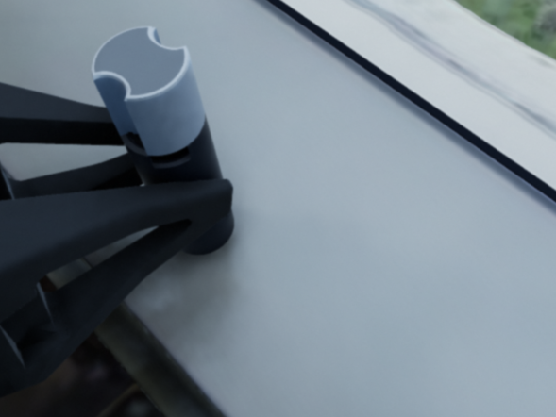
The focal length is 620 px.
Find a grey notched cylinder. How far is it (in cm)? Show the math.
Position in the image: (128, 90)
Endpoints: (124, 31), (180, 148)
Size in the image = sqrt((180 - 124)^2 + (148 - 31)^2) = 130 px
Real size: about 3.2 cm
Distance from the camera = focal length * real size / size in the image = 620 * 3.2 / 130 = 15.3 cm
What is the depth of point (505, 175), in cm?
22.8
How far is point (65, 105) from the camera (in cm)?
17.3
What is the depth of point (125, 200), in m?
0.160
